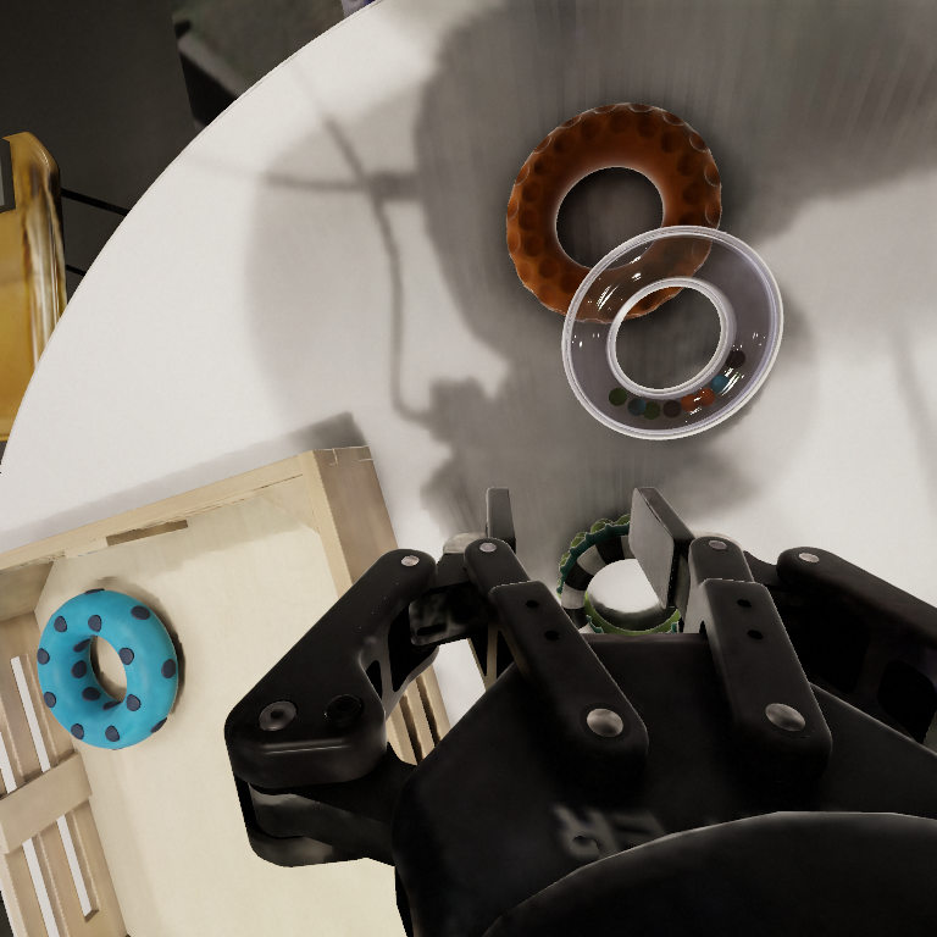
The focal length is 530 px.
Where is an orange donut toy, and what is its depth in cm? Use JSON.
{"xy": [574, 148], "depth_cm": 21.7}
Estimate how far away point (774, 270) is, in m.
0.220
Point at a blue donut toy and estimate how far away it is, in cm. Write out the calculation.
Location: (156, 659)
Opposite edges: (62, 605), (153, 733)
Size in the image = √((153 - 62)² + (733 - 605)²) = 157 px
Actual size ≈ 9.3 cm
Distance from the camera = focal length × actual size / size in the image = 530 × 9.3 / 157 = 31.4 cm
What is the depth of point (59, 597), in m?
0.347
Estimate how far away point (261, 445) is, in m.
0.298
